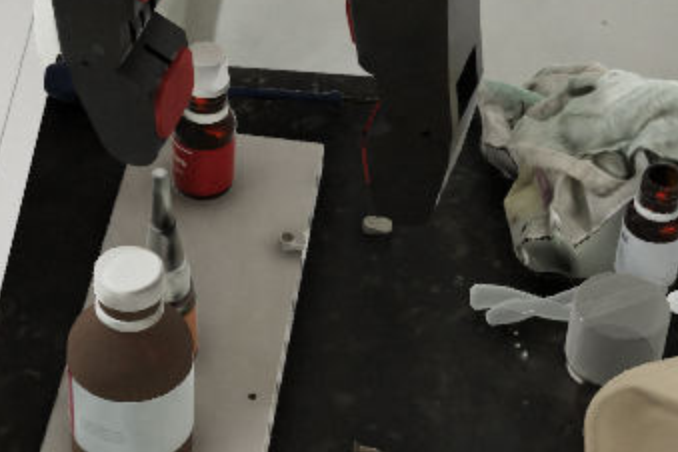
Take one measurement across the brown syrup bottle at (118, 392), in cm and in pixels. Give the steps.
Actual span ≈ 5.4 cm
Opposite edges: (68, 392), (193, 392)
Span in pixels = 193 − 68 = 125 px
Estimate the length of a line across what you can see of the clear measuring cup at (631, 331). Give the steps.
Actual span ≈ 4.6 cm
Opposite edges: (570, 321), (665, 338)
Span in pixels = √((665 − 570)² + (338 − 321)²) = 97 px
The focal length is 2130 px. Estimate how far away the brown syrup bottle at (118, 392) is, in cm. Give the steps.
Depth = focal length × actual span / span in pixels = 2130 × 5.4 / 125 = 92.0 cm
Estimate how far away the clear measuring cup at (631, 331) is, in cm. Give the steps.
Depth = focal length × actual span / span in pixels = 2130 × 4.6 / 97 = 101.0 cm
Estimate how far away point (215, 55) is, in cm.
103.4
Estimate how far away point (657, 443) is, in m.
0.996
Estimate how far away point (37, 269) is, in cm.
106.3
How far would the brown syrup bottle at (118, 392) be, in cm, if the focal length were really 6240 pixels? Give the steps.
Depth = focal length × actual span / span in pixels = 6240 × 5.4 / 125 = 269.6 cm
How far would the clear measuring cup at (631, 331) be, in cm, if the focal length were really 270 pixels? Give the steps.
Depth = focal length × actual span / span in pixels = 270 × 4.6 / 97 = 12.8 cm
